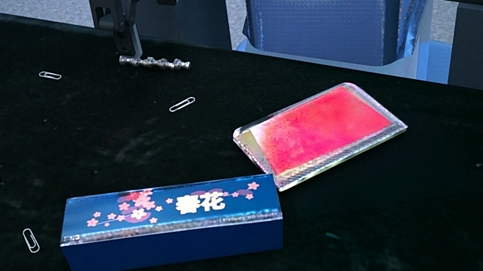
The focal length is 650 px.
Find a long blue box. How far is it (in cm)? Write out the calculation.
Pixel: (210, 215)
Endpoints: (60, 238), (281, 211)
Apparent span = √((281 − 60)² + (238 − 211)²) = 223 px
True span ≈ 16.0 cm
Depth = focal length × true span / apparent span = 650 × 16.0 / 223 = 46.6 cm
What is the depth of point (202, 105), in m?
0.627
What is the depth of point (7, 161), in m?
0.604
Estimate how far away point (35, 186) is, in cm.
57.3
